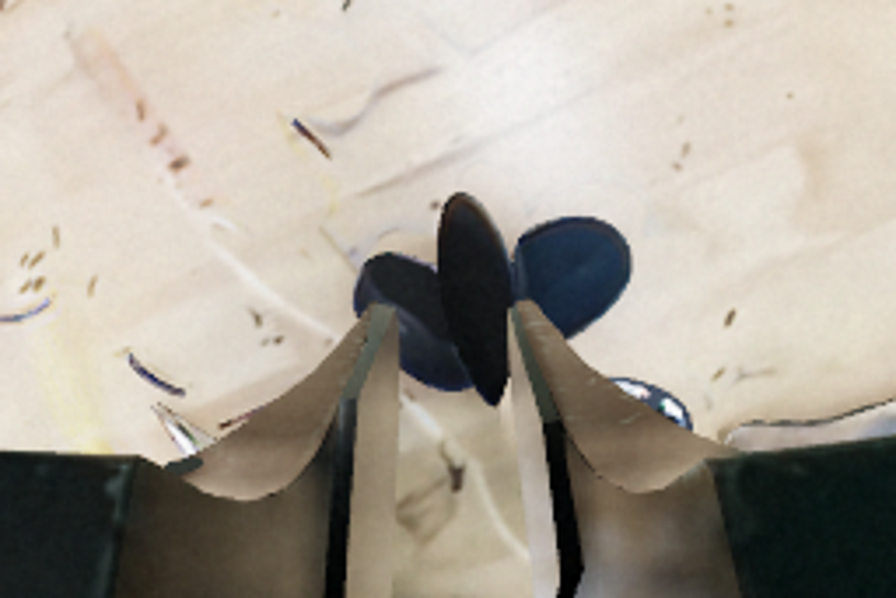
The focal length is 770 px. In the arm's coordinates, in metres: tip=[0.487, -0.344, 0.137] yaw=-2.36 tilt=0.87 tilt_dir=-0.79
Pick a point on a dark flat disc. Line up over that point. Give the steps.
Dark flat disc: pixel (579, 281)
Going straight down, the gripper lands at: (449, 270)
Offset right in the image: about 0.037 m
Offset up in the image: about -0.004 m
Image right, in the arm's axes = (cos(yaw), sin(yaw)) = (cos(-2.36), sin(-2.36)) = (-0.710, -0.704)
Image up, in the arm's axes = (-sin(yaw), cos(yaw)) = (0.704, -0.710)
Move = offset right * image right + offset up * image up = 0.037 * (-0.710, -0.704) + (-0.004) * (0.704, -0.710) = (-0.029, -0.023) m
Goal = tip + move = (0.487, -0.344) + (-0.029, -0.023) = (0.458, -0.367) m
Length of the move = sqrt((-0.029)^2 + (-0.023)^2) = 0.037 m
Lined up to begin with (within 0.02 m)? 0.037 >= 0.02, so no
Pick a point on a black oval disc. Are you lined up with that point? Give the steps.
Black oval disc: pixel (470, 278)
Going straight down, the gripper lands at: (449, 270)
Offset right in the image: about 0.006 m
Offset up in the image: about -0.001 m
Image right, in the arm's axes = (cos(yaw), sin(yaw)) = (cos(-2.36), sin(-2.36)) = (-0.710, -0.704)
Image up, in the arm's axes = (-sin(yaw), cos(yaw)) = (0.704, -0.710)
Move = offset right * image right + offset up * image up = 0.006 * (-0.710, -0.704) + (-0.001) * (0.704, -0.710) = (-0.005, -0.004) m
Goal = tip + move = (0.487, -0.344) + (-0.005, -0.004) = (0.482, -0.348) m
Length of the move = sqrt((-0.005)^2 + (-0.004)^2) = 0.006 m
Lined up (within 0.02 m)? 0.006 < 0.02, so yes
